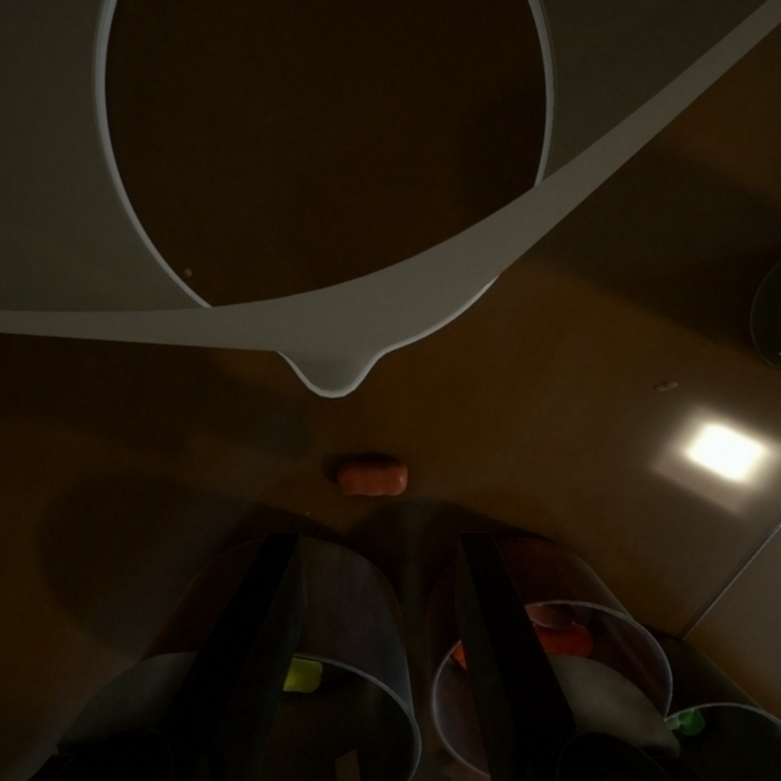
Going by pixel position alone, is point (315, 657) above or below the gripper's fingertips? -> Below.
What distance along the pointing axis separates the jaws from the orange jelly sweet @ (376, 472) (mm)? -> 36mm.
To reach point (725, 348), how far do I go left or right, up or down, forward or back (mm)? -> Right 113mm; up 47mm; forward 43mm.
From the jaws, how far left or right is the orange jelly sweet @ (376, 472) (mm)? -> Left 2mm.
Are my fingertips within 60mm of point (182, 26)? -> No.
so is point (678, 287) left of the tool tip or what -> No.
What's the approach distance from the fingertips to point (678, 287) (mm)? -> 43mm.
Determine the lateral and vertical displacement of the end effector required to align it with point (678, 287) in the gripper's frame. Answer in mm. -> Right 94mm; up 66mm.
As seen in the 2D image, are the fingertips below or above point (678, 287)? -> Below.
